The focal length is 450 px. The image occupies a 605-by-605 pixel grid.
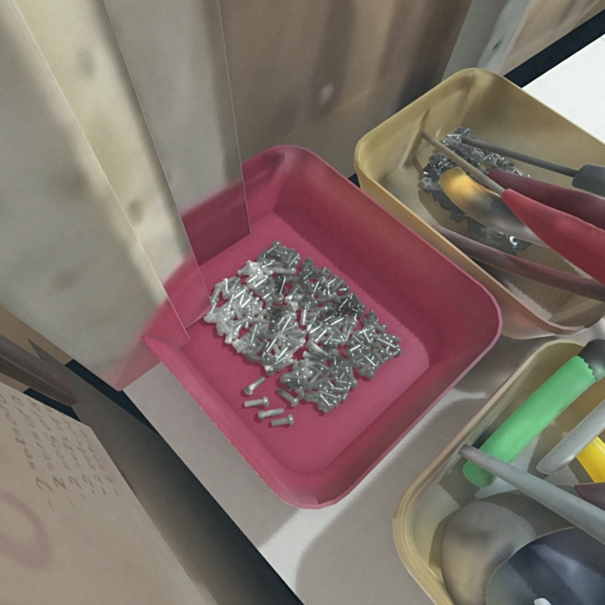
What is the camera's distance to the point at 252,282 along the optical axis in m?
0.300

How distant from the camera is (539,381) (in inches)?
10.88

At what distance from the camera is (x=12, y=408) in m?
0.180

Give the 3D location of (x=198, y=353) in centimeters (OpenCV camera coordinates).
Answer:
(-6.6, 3.2, 28.3)

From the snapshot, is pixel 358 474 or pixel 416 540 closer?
pixel 358 474

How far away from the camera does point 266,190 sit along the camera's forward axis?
12.55 inches

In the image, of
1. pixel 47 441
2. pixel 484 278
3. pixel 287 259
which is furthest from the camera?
pixel 287 259

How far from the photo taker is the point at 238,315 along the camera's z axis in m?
0.289

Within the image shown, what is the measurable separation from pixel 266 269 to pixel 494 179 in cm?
17.9

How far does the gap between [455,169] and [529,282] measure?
9.5cm

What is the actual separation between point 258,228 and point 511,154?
7.84 inches

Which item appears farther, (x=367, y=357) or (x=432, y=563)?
(x=367, y=357)

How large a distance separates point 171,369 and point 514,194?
24.0 centimetres

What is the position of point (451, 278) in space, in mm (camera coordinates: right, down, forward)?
(91, -15, 275)

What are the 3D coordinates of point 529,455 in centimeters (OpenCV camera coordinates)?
(13.3, 9.0, 26.3)

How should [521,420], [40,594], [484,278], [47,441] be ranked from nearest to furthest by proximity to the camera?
[40,594] < [47,441] < [521,420] < [484,278]

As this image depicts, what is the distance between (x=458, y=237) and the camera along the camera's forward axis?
1.018ft

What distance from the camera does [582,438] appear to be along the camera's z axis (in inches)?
9.56

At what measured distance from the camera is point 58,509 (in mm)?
155

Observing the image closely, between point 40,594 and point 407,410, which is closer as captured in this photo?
point 40,594

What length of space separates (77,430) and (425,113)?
1.052 ft

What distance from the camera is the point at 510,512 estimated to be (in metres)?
0.232

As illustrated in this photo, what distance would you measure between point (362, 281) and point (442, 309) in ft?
0.187
